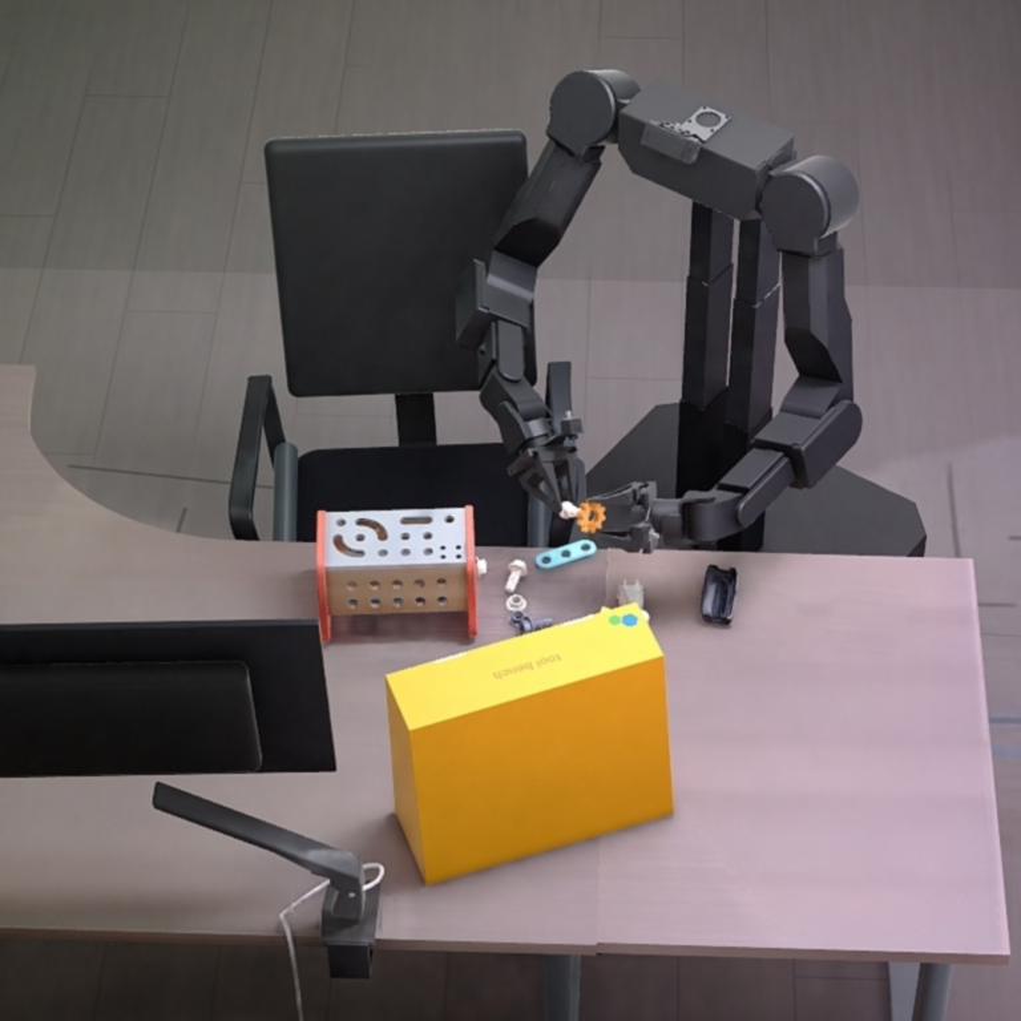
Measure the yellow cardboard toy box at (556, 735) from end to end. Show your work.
True size ≈ 41.1 cm
Edge pixels: (393, 783), (667, 704)
Size in the image = √((667 − 393)² + (783 − 704)²) = 285 px
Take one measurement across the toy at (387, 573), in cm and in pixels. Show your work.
True size ≈ 24.3 cm
Edge pixels: (316, 576), (474, 571)
Size in the image = √((474 − 316)² + (576 − 571)²) = 158 px
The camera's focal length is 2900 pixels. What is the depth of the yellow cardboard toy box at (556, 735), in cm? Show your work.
Distance = focal length × true size ÷ size in the image = 2900 × 41.1 ÷ 285 = 418.2 cm
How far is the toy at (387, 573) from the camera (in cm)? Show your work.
Distance = focal length × true size ÷ size in the image = 2900 × 24.3 ÷ 158 = 446.0 cm
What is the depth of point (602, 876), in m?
4.221
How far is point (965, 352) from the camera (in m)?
6.069
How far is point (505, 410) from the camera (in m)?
4.567
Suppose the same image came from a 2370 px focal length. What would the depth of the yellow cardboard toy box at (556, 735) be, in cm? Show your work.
Distance = focal length × true size ÷ size in the image = 2370 × 41.1 ÷ 285 = 341.8 cm
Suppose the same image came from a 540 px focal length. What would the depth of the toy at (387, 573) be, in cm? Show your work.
Distance = focal length × true size ÷ size in the image = 540 × 24.3 ÷ 158 = 83.1 cm
